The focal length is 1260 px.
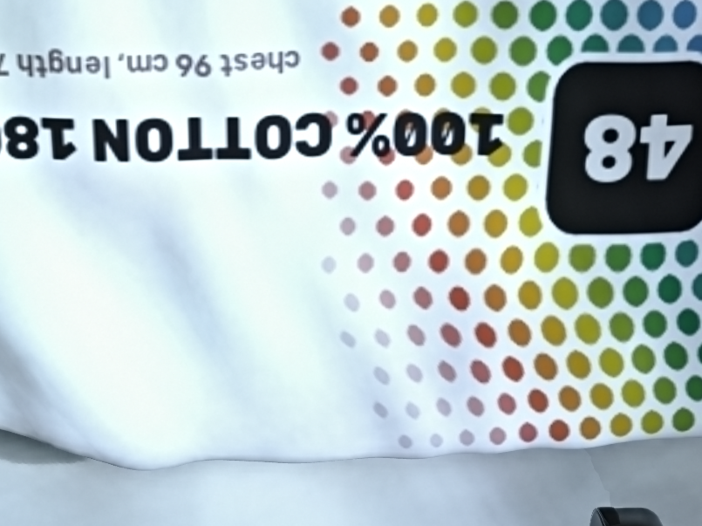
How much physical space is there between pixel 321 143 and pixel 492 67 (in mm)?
39

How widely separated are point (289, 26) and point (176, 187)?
0.041 m

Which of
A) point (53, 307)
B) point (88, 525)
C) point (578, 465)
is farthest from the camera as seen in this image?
point (578, 465)

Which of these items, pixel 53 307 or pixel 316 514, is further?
pixel 316 514

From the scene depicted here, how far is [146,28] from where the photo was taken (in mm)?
255

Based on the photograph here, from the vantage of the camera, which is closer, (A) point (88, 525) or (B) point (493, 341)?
(B) point (493, 341)

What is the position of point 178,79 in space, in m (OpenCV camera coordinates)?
(-0.036, -0.038, 0.258)

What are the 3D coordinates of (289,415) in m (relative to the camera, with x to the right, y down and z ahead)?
(-0.014, 0.035, 0.287)

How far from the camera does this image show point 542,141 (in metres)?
0.269

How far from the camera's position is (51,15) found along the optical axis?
9.89 inches

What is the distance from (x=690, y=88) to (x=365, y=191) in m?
0.071

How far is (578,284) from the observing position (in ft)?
0.925

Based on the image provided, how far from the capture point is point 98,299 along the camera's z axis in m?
0.276

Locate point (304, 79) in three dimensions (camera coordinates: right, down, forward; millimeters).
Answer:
(-10, -38, 264)

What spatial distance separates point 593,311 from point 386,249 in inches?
1.93

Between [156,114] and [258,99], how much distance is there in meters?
0.021

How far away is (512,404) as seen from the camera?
0.291m

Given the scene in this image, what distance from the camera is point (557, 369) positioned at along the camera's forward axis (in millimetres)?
289

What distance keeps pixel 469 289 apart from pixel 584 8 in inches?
2.53

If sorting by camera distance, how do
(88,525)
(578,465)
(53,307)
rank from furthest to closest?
(578,465)
(88,525)
(53,307)

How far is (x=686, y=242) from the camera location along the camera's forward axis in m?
0.281

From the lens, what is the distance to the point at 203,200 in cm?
26.5

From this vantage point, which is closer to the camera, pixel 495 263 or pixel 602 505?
pixel 495 263
